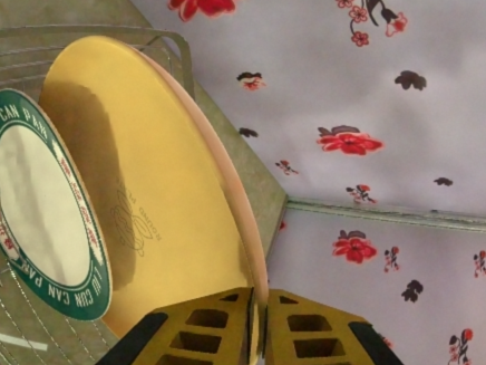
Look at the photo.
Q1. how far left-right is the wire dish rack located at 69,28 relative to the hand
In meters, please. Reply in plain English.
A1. The arm's lateral step to align the jaws with the wire dish rack located at 69,28 is 0.145m to the left.

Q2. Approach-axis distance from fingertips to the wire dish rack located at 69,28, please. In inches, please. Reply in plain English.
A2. To be level with the wire dish rack located at 69,28, the gripper must still advance 3.6in.

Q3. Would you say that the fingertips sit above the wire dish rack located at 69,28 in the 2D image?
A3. No.

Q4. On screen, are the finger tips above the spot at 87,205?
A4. No.

